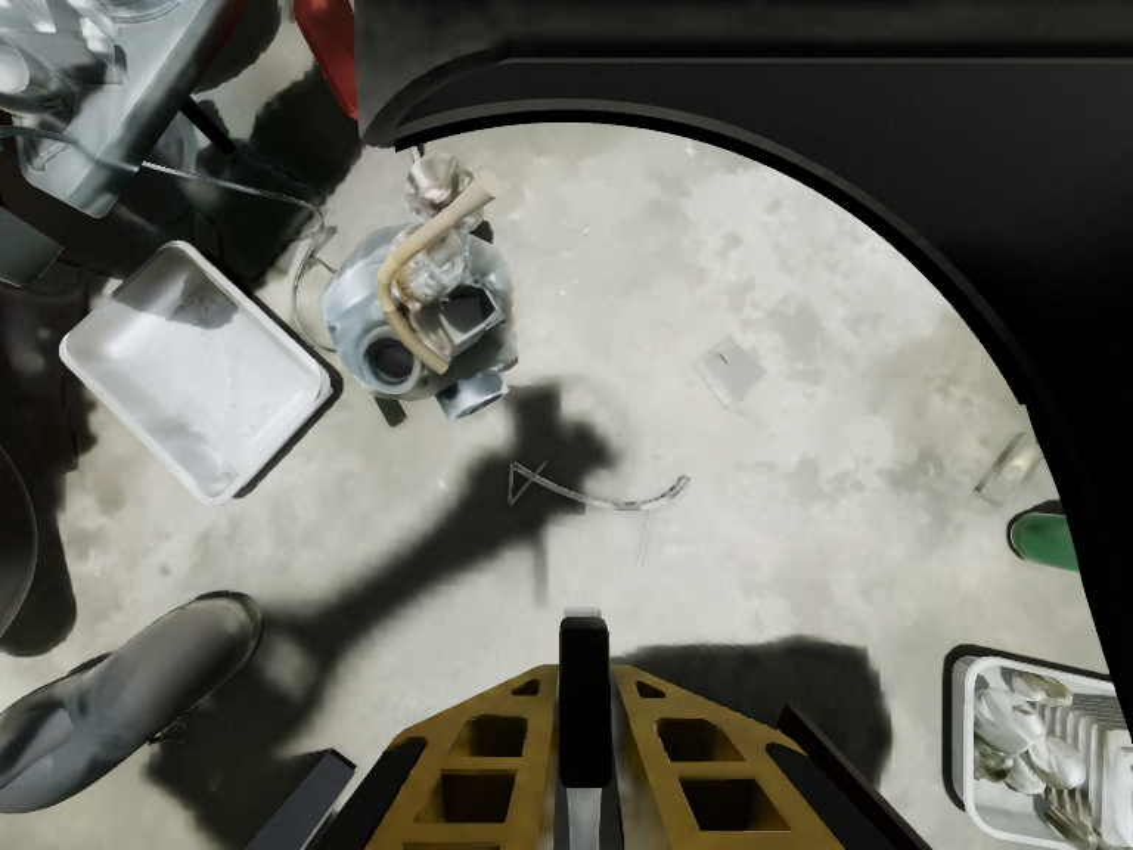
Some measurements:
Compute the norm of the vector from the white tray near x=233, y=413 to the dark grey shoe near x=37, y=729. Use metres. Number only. 0.409
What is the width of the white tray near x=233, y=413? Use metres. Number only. 0.221
